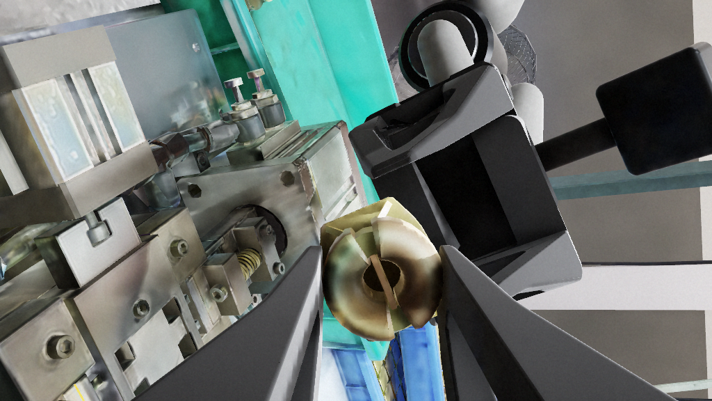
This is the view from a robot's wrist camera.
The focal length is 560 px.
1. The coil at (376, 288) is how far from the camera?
approx. 5.3 inches
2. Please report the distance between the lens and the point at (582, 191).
approx. 33.9 inches
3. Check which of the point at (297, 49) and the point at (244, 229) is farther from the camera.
the point at (297, 49)
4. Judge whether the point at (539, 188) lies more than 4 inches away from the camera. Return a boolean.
true
